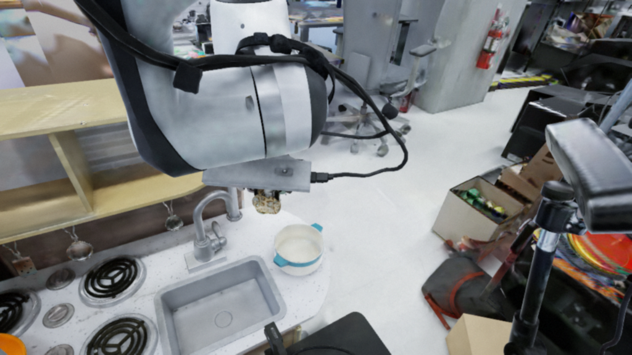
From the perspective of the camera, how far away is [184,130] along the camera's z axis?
25.9cm

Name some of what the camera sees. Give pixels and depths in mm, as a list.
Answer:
- open carton (459,235): 1576 mm
- tap spout (198,219): 700 mm
- hanging utensil (78,251): 699 mm
- sink (246,294): 802 mm
- white bowl (295,246): 845 mm

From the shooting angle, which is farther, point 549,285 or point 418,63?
point 418,63

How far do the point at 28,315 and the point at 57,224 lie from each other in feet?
0.89

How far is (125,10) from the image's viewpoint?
0.15 meters

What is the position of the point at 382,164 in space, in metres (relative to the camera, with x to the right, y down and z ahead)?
(0.451, -0.086, 2.180)

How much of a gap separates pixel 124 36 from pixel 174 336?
0.71 m

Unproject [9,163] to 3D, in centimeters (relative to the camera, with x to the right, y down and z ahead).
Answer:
(-54.2, -2.6, 56.7)

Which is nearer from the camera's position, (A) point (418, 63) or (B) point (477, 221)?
(B) point (477, 221)

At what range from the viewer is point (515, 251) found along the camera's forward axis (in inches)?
43.85

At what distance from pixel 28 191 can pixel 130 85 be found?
22.55 inches

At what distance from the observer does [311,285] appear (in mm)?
762

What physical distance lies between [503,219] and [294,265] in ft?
4.33

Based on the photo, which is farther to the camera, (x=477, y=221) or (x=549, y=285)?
(x=477, y=221)

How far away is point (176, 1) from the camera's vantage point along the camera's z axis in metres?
0.15

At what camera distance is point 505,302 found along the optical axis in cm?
125.0

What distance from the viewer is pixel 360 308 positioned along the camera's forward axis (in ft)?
4.39

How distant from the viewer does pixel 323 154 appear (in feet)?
7.30
